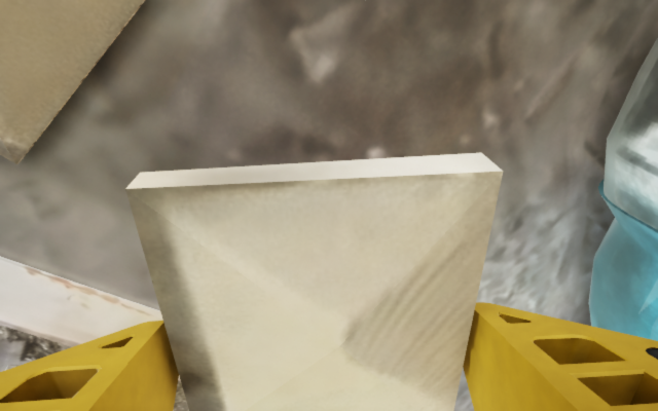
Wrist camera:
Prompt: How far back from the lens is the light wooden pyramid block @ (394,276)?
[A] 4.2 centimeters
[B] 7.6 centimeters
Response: [B] 7.6 centimeters

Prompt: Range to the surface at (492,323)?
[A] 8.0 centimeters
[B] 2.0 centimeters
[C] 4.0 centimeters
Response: [A] 8.0 centimeters

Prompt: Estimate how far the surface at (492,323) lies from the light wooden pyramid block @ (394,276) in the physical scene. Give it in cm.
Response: 2.2 centimeters

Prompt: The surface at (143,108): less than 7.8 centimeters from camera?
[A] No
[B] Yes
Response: [A] No

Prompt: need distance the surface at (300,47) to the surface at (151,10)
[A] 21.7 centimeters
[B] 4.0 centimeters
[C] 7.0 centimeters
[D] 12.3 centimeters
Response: [B] 4.0 centimeters

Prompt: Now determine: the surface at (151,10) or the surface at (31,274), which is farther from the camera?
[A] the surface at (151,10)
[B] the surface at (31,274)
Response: [B] the surface at (31,274)

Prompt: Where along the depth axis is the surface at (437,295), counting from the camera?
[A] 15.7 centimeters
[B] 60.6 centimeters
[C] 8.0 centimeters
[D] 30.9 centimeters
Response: [C] 8.0 centimeters

